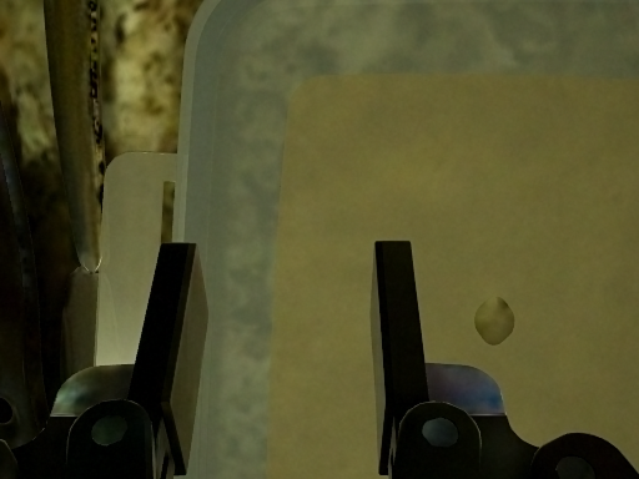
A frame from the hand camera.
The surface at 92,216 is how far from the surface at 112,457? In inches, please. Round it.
Approx. 5 in.
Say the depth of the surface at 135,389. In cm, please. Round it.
Approx. 12 cm.
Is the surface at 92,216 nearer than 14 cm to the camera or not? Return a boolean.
False
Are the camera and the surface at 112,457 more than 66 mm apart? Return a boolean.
True
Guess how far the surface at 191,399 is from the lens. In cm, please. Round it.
Approx. 14 cm.
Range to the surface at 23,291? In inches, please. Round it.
Approx. 8 in.
